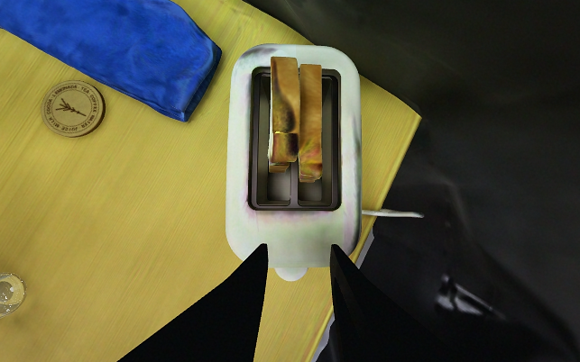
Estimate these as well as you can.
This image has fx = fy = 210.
Between the bread slice at column 285, row 152 and the brown coaster at column 63, row 105, the one that comes first in depth is the bread slice.
From the brown coaster at column 63, row 105 to the toaster power cord at column 366, row 212 it is fifty-three centimetres.
The camera sees point column 65, row 60 at a depth of thirty-five centimetres.
The camera sees the blue towel at column 127, row 55 at a depth of thirty-four centimetres.
The image puts the toaster power cord at column 366, row 212 at a depth of thirty-four centimetres.
The range from the camera to point column 76, row 283 is thirty-six centimetres.
